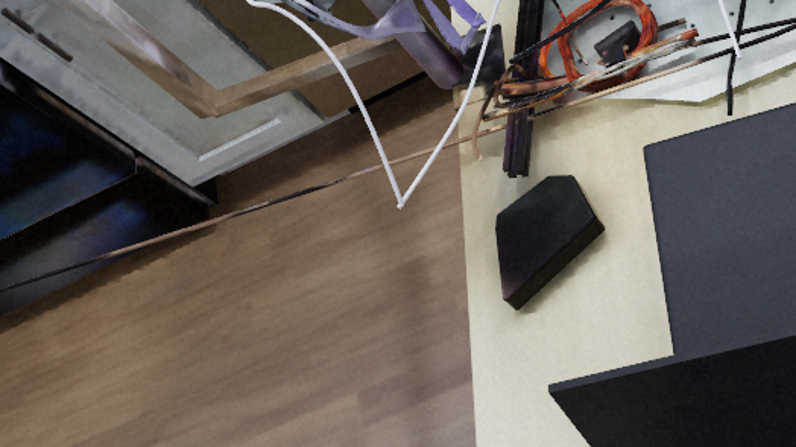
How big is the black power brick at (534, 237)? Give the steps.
True size ≈ 10.9 cm
Endpoints: (500, 270), (584, 191)
Apparent size = √((584 − 500)² + (270 − 191)²) = 115 px
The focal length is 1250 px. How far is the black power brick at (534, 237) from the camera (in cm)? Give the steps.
Distance = focal length × true size / apparent size = 1250 × 10.9 / 115 = 118.5 cm
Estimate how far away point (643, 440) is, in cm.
90.9
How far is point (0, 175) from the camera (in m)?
2.04
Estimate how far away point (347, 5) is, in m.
1.98
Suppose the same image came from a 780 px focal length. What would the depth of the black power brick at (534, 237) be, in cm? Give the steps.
Distance = focal length × true size / apparent size = 780 × 10.9 / 115 = 73.9 cm
